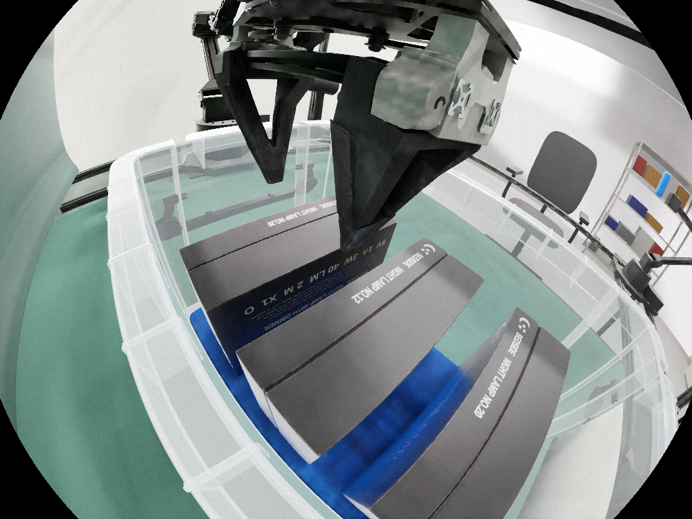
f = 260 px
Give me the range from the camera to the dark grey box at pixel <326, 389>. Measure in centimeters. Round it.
9 cm
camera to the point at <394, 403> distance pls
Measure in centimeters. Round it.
17 cm
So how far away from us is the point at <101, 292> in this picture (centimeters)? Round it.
20 cm
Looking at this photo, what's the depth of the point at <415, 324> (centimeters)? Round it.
12 cm
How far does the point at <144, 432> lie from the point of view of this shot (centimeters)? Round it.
12 cm
